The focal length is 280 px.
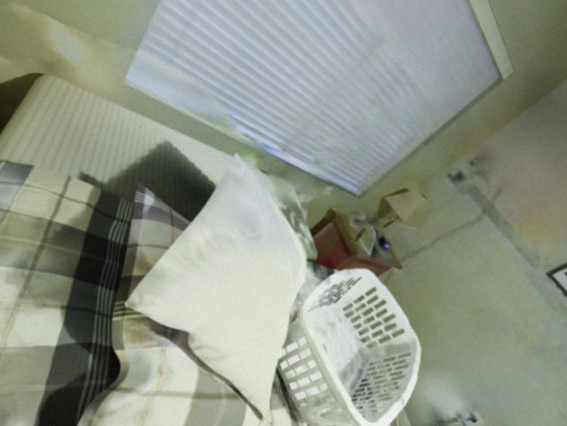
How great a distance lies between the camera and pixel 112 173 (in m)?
1.026

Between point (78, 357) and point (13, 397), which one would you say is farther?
point (78, 357)

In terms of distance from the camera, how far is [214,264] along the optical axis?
62.4cm

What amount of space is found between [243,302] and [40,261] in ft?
1.516

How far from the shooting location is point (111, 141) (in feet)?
3.647

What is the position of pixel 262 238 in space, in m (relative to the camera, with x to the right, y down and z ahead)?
(-0.053, 0.070, 0.767)

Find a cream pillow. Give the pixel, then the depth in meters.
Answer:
(248,303), 0.670 meters

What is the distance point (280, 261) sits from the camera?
0.817 m

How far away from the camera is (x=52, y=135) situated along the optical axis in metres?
0.968

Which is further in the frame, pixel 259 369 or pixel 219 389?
pixel 259 369

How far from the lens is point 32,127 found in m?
0.943

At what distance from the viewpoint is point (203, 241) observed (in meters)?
0.650

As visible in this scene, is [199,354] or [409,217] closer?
[199,354]

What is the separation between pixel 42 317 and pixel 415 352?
115.3 cm

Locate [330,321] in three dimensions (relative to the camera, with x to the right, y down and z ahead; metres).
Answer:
(0.215, 0.488, 1.254)

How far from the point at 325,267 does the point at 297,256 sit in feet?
1.875

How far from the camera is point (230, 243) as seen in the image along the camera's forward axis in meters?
0.683

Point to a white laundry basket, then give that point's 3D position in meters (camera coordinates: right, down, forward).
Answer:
[320,379], at (0.107, 0.470, 0.795)

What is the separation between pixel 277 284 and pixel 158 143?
888 mm
